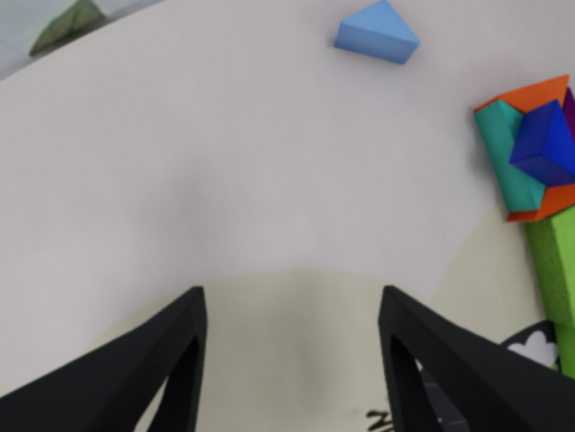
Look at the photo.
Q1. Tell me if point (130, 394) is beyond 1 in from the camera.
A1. Yes

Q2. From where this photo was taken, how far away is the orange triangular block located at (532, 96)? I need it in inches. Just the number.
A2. 6.9

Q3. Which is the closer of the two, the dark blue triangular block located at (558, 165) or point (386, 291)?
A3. point (386, 291)

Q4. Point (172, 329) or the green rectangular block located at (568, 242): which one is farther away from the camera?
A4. green rectangular block located at (568, 242)

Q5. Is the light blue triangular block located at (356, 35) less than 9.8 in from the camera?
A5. Yes

